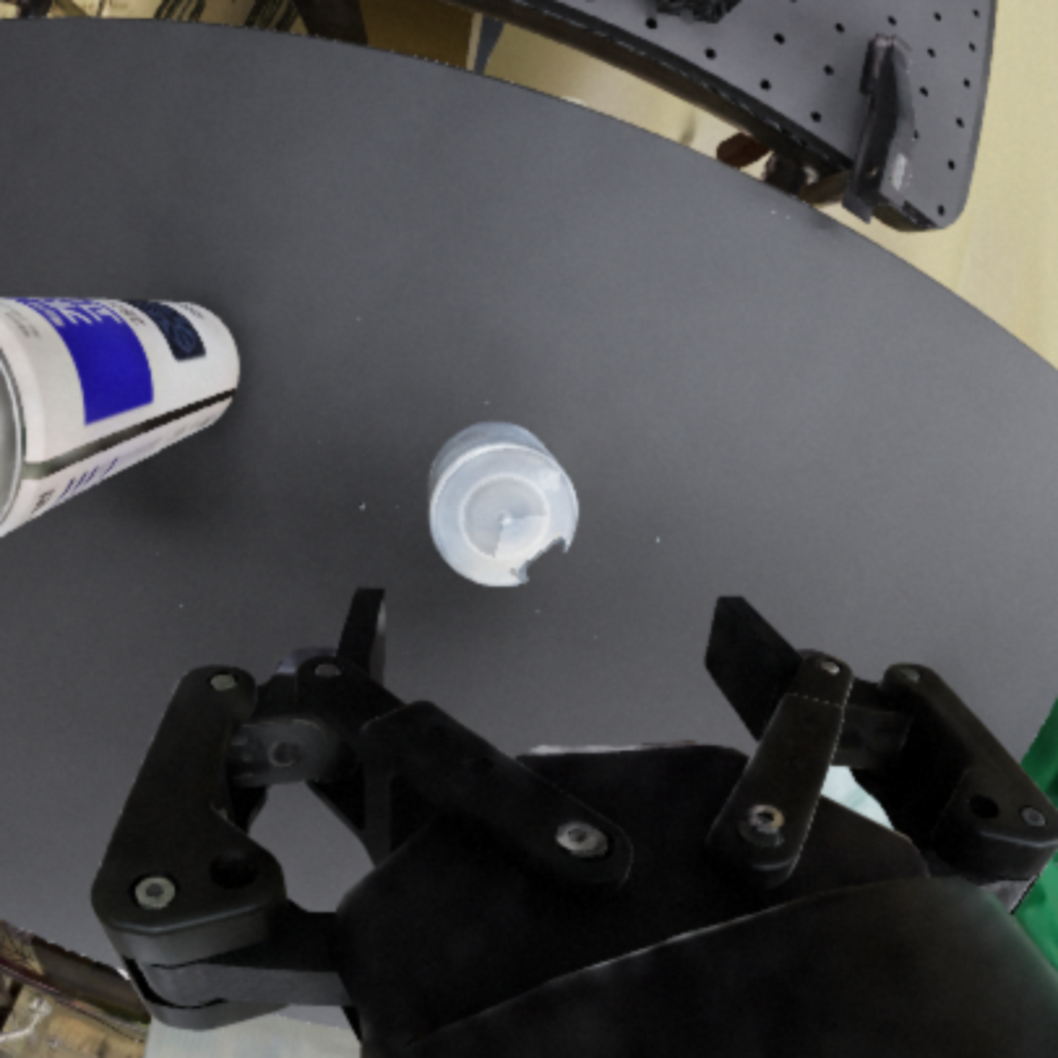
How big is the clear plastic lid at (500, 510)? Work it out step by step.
Actual size: about 6.4 cm
Opposite edges: (445, 442), (538, 557)
Size in the image = sqrt((538 - 445)^2 + (557 - 442)^2) = 148 px
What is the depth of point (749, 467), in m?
0.296
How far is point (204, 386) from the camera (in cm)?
22.7
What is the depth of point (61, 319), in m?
0.139
